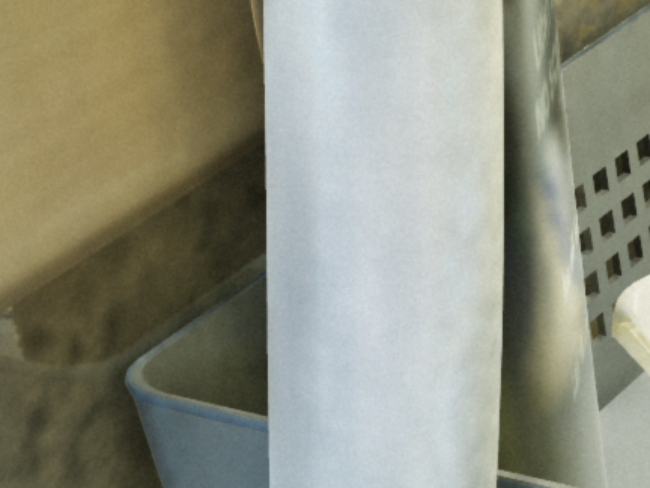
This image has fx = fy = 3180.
Is the surface at x=340, y=137 out past 0.18 metres from the camera? Write 1 for yes and 0 for no.
Answer:
1
From the camera, how far is the surface at x=157, y=204, in m? Answer in a sentence.
Answer:
It's 0.42 metres away.
What's the camera depth reading for the surface at x=631, y=15, in m? Tell me briefly.
Answer:
Depth: 0.54 metres.
Which is more close to camera, the surface at x=518, y=176 or the surface at x=453, y=8? Tell me briefly.
Answer:
Looks like the surface at x=453, y=8.
In the actual world, the surface at x=453, y=8 is how far from the surface at x=157, y=204, in m? Answer in a sentence.
Answer:
It's about 0.09 metres.
Estimate the distance between the camera and the surface at x=516, y=413. I need it in m. Tell me briefly.
Answer:
0.43 metres.
Let me know whether the surface at x=27, y=243 is farther from the camera than 0.2 metres. Write 1 for yes and 0 for no.
Answer:
1
